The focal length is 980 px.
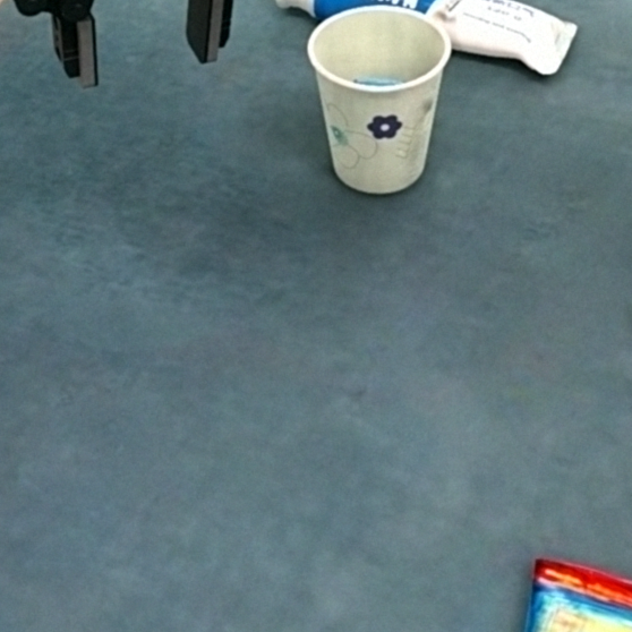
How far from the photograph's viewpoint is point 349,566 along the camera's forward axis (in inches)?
16.80

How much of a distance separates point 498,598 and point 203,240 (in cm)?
25.5

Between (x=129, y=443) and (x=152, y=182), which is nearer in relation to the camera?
(x=129, y=443)

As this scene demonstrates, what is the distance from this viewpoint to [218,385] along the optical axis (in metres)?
0.49

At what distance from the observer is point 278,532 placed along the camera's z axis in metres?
0.44

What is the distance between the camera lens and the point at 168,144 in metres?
0.61

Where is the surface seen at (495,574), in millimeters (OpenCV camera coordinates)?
(76, 111, 422)

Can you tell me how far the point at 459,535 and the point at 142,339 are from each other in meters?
0.19

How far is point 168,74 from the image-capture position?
0.65 metres

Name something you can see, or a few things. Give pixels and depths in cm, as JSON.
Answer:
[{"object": "white paper cup", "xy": [391, 119], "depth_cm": 51.8}]

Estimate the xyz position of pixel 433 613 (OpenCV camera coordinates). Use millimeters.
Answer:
(49, 124, 412)

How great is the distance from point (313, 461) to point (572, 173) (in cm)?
23.8

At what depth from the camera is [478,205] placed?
0.56m

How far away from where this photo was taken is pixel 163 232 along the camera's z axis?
22.01 inches

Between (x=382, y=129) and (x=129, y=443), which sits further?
(x=382, y=129)

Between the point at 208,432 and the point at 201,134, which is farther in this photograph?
the point at 201,134

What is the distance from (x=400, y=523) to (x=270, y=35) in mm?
372

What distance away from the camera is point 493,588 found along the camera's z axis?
1.371 ft
